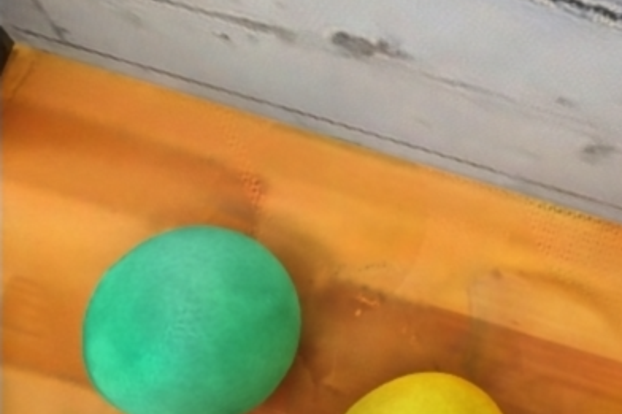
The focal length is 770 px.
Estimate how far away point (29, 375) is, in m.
0.260
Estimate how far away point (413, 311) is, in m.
0.274
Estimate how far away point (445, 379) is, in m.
0.226
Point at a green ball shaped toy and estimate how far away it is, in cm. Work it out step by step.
Pixel: (167, 362)
Edge pixels: (82, 327), (299, 327)
Apparent size = 299 - 82 = 217 px
Physical size: about 6.1 cm
Distance from the camera = focal length * physical size / apparent size = 770 * 6.1 / 217 = 21.6 cm
